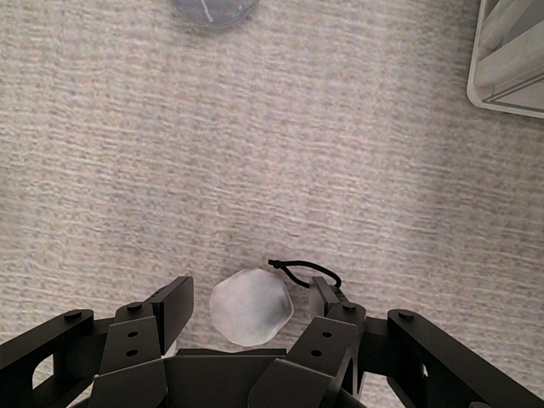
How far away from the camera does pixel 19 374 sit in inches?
2.54

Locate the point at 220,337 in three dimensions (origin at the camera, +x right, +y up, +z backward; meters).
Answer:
(-0.034, -0.088, -0.165)

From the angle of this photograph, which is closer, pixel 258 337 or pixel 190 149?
pixel 258 337

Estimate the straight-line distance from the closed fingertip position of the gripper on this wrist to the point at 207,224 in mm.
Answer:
54

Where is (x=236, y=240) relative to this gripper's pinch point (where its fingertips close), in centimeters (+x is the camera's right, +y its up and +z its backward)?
(-1.2, 2.6, -2.5)

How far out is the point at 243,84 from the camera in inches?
6.28

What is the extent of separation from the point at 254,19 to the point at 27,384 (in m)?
0.197

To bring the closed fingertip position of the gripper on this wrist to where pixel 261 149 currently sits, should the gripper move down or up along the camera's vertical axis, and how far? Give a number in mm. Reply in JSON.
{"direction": "up", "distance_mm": 85}

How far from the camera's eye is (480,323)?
0.538 feet

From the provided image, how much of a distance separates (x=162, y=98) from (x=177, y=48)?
0.033m

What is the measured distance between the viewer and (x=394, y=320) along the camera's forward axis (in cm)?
8.4

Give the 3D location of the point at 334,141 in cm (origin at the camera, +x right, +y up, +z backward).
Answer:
(4.0, 4.0, -16.0)

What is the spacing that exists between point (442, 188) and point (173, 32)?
0.656 feet

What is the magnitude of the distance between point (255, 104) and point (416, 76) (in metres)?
0.104

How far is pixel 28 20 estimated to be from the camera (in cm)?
16.0

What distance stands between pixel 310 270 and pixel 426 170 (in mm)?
99

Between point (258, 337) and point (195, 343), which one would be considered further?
point (195, 343)

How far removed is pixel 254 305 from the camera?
0.125 meters

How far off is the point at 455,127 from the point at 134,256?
0.736 ft

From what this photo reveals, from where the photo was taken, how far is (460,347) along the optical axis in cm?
6.9

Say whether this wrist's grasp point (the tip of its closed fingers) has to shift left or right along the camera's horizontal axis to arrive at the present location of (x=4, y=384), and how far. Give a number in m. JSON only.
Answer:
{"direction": "left", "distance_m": 0.054}

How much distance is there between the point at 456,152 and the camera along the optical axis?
16.0 cm

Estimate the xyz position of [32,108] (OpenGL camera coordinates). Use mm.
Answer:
(-154, 62, -161)

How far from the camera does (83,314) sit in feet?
0.290
